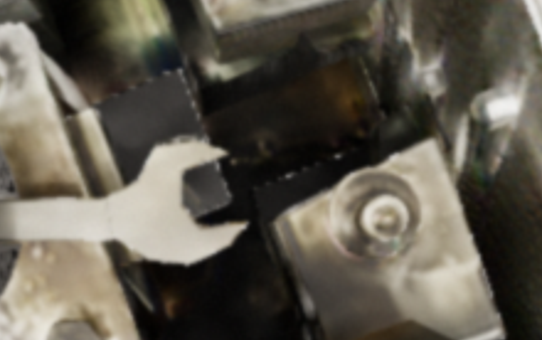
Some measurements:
From where this photo was taken, how far away is pixel column 70, row 156, in inches?
7.3 inches.
What's the straight distance from pixel column 112, row 82 over to the open-end wrench at pixel column 173, row 235, in inches?
6.1 inches.
Pixel column 412, row 94: less than 20 inches from camera?
Yes.
Which is more close to camera, pixel column 424, row 85 or the open-end wrench at pixel column 173, row 235?
The open-end wrench at pixel column 173, row 235.
Could you check if pixel column 163, row 65 is closer to the camera than 20 inches?
Yes.
